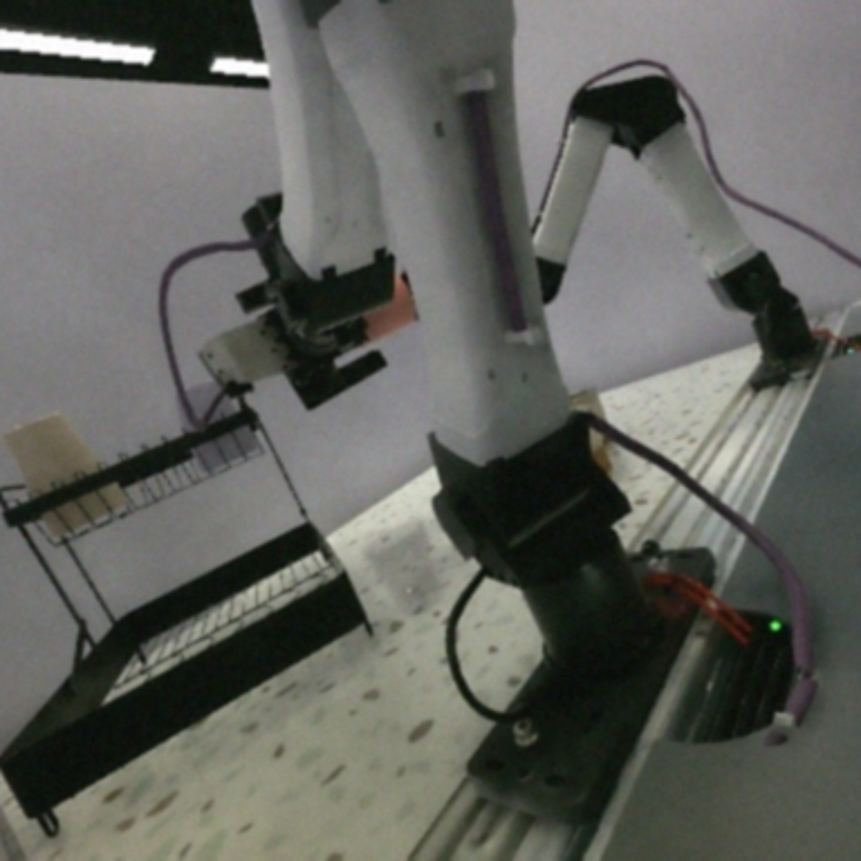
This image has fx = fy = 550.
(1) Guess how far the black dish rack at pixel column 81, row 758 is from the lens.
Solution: Somewhere near 16.1 in.
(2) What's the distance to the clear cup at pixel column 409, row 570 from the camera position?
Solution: The depth is 19.6 in.
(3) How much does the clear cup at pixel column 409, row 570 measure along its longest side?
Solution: I'd guess 3.5 in.
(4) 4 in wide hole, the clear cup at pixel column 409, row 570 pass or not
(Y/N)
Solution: Y.
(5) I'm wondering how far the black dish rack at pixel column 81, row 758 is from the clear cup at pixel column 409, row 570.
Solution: 10.9 in
